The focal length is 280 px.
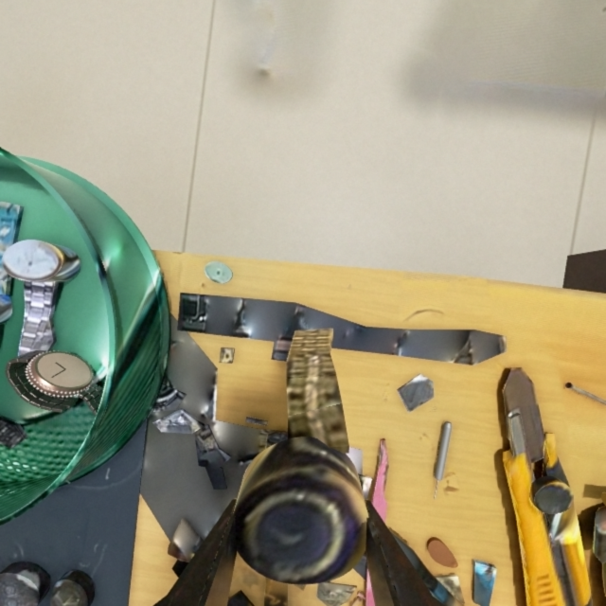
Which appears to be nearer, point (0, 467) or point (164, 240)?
point (0, 467)

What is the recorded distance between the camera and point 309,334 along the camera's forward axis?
0.139m

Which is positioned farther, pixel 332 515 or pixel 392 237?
pixel 392 237

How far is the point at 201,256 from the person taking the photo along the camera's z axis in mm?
221

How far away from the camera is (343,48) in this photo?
0.454 m

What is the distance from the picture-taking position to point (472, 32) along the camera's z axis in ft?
1.458

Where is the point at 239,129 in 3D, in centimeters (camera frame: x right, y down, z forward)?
(-10.5, -28.5, 46.5)

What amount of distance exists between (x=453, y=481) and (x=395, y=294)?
0.150 metres

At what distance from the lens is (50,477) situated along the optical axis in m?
0.221

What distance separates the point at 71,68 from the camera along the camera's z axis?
1.557ft

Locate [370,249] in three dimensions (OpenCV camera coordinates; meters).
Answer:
(0.110, -0.087, 0.461)

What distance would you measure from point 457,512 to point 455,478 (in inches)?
1.05

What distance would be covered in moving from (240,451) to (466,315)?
0.666 feet

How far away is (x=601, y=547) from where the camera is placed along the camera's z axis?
0.650 feet

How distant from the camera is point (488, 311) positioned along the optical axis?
0.213 metres

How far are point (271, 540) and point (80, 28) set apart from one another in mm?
747

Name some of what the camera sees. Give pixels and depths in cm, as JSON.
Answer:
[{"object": "gold watch", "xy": [311, 477], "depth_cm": 6.9}, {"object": "irregular dark grey sheet", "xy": [175, 467], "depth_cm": 22.5}, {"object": "long black strap", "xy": [211, 311], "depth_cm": 21.8}, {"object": "yellow utility knife", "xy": [551, 516], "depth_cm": 20.4}]

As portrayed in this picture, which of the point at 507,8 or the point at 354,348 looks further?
the point at 507,8
